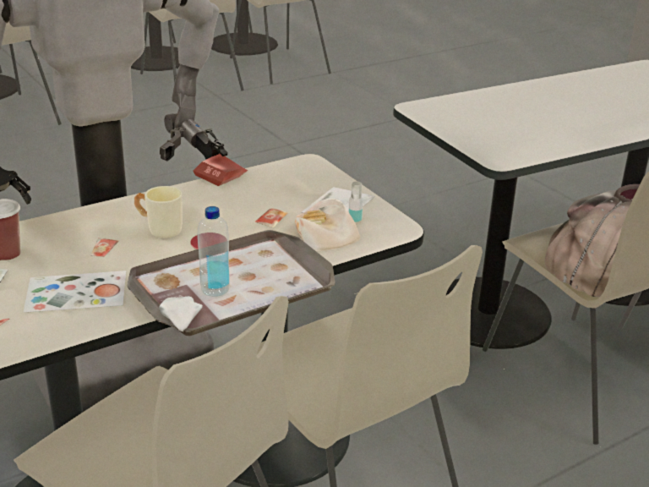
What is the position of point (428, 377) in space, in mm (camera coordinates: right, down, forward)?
(242, 313, 2162)

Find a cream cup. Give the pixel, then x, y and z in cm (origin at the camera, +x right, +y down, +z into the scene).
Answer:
[162,222], at (-39.4, -5.0, 225.4)

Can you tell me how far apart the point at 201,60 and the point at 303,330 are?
86.4 cm

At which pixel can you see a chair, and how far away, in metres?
(635, 277), 2.614 metres

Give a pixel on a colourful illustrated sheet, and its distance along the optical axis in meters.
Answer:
[59, 288], 2.066 meters

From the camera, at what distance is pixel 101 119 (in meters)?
2.417

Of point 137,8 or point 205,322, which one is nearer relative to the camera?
point 205,322

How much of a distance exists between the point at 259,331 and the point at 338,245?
0.526 meters

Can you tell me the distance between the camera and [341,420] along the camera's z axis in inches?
80.48

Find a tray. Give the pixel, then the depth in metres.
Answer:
[295, 247], 2.228 metres

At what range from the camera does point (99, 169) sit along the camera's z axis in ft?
8.170

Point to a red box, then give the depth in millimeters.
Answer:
(216, 175), 2558 millimeters

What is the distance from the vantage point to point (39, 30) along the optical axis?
226.8 centimetres

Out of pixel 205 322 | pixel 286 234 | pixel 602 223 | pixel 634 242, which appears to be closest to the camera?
pixel 205 322

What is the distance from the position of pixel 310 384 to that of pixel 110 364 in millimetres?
681

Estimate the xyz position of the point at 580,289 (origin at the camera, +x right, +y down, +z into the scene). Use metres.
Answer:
(0.737, 0.133, 2.667)

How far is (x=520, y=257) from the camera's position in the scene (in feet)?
9.414

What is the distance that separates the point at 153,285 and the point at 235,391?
1.265 feet

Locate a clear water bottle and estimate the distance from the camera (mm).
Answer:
(212,280), 2017 mm

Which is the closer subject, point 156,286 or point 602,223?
point 156,286

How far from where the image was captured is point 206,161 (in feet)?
8.528

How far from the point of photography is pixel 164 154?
263.6cm

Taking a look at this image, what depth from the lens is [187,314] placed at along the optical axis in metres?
1.925
